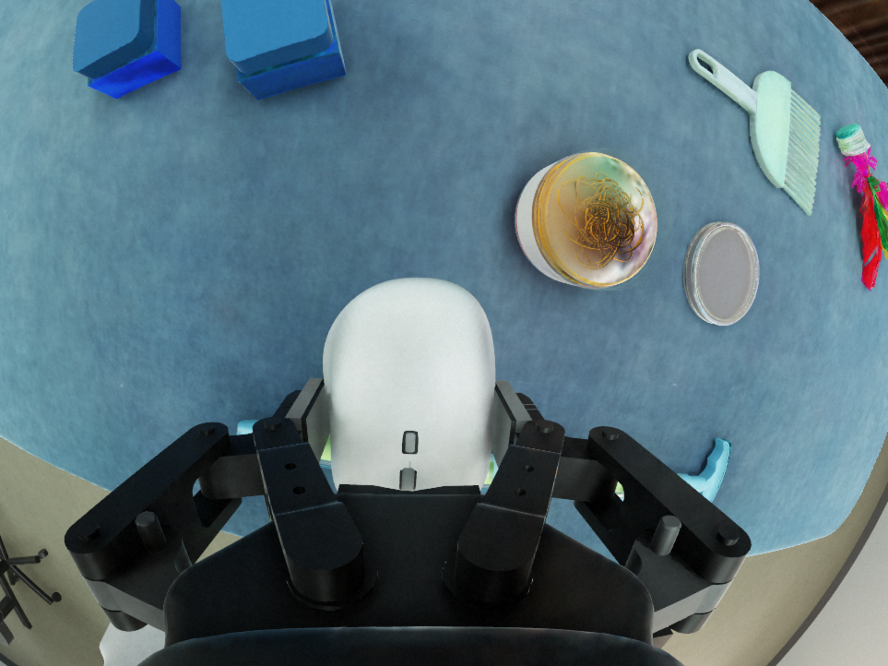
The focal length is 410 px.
For alignment with the blue cube at (x=132, y=22), how should the TCP move sideways and vertically in the tool frame?

Lining the jaws up with the blue cube at (x=132, y=22) requires a translation of 0.173m to the left and 0.213m up.

Is the separation between the pale green hand brush at (x=770, y=111) and the tool tip below 0.28m?

no

Camera-to-jar at (x=590, y=220) range?

In this image, the depth of the jar at (x=590, y=220) is roughly 0.197m.

